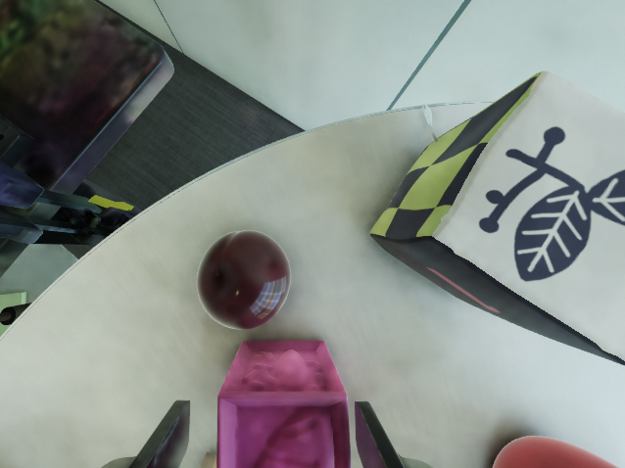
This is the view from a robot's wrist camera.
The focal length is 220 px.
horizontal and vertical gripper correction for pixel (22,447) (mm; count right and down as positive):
[-165, 47]
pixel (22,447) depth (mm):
143
